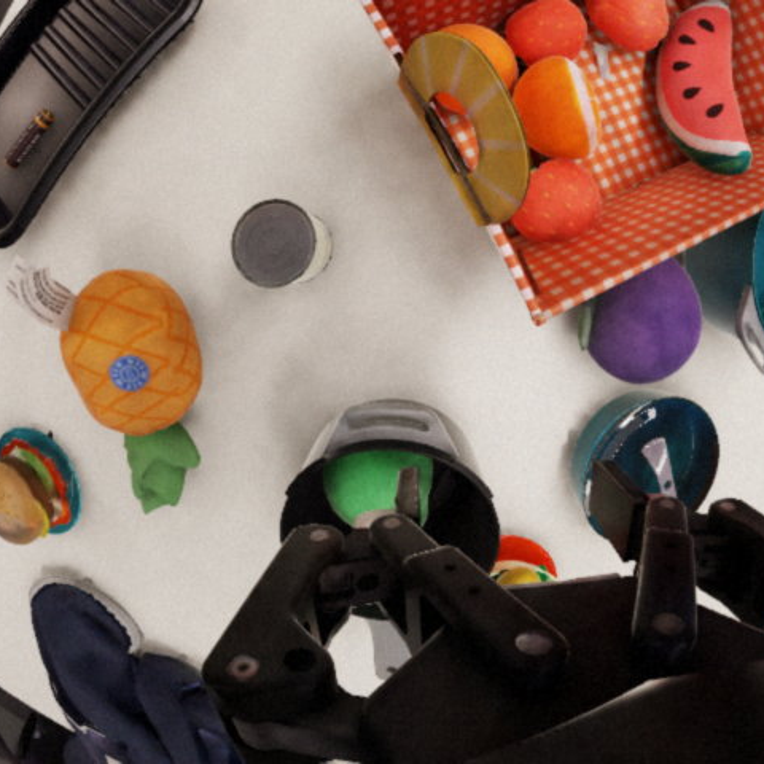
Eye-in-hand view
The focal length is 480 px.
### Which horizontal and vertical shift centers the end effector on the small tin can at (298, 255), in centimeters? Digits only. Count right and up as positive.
(-9.0, 8.5)

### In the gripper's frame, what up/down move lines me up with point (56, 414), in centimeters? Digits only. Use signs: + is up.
-1.4

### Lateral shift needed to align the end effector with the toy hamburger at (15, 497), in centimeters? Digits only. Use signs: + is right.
-31.6

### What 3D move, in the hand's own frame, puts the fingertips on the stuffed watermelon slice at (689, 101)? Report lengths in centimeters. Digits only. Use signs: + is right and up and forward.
(12.8, 18.8, 8.6)

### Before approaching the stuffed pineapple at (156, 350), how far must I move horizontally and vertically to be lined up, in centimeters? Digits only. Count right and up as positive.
(-16.4, 4.2)

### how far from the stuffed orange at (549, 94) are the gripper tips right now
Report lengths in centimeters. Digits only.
18.3

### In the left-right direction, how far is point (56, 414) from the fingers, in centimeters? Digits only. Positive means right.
-31.1

